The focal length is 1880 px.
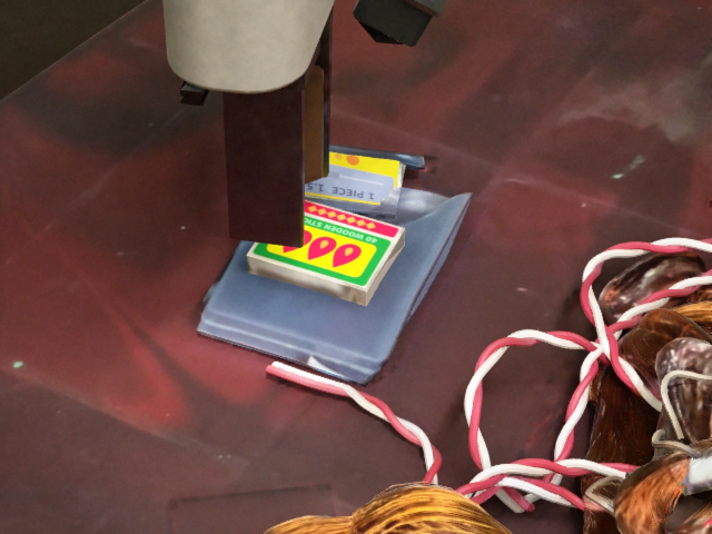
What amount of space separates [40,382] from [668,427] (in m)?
0.23

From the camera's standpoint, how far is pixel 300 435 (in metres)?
0.66

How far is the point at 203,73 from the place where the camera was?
0.57 meters

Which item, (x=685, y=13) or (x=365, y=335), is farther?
(x=685, y=13)

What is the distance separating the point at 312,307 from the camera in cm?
70.2

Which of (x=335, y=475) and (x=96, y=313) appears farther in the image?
(x=96, y=313)

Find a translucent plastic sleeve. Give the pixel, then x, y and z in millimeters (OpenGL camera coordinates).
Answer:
(312, 344), at (-16, -28, -692)

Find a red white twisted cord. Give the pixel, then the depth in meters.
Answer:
[561,464], 0.622 meters

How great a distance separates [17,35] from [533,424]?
1.66 m

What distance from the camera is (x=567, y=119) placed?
821 mm

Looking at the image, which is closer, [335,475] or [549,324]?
[335,475]

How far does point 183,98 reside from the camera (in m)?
0.58

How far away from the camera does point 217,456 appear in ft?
2.14

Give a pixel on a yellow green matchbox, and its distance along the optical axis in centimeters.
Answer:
(356, 272), 70.4 centimeters

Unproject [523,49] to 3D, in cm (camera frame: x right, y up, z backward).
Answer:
(7.7, 10.0, -86.6)

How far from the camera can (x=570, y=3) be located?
898mm

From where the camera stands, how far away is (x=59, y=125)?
2.663 ft

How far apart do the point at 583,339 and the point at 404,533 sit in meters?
0.18

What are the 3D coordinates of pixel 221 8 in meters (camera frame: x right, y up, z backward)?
(-0.039, 0.076, -0.552)
